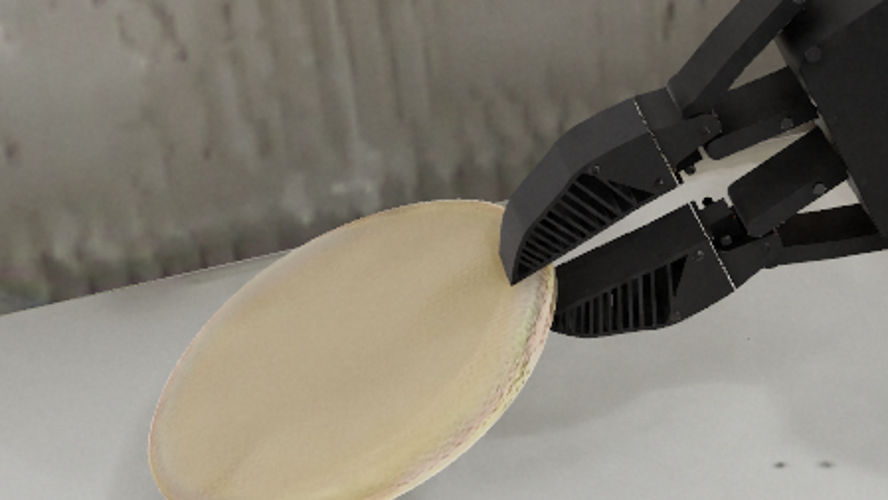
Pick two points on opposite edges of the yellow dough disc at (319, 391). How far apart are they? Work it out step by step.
Real size ≈ 13.2 cm
Edges: (163, 496), (504, 268)
Size in the image = √((504 − 163)² + (496 − 268)²) = 410 px
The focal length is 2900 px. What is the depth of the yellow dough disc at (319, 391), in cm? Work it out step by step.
Distance from the camera = focal length × real size / size in the image = 2900 × 13.2 / 410 = 93.4 cm
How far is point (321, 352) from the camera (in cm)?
95.4
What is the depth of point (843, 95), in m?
0.886
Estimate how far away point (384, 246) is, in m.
0.984
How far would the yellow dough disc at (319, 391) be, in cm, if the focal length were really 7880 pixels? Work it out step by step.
Distance from the camera = focal length × real size / size in the image = 7880 × 13.2 / 410 = 253.7 cm
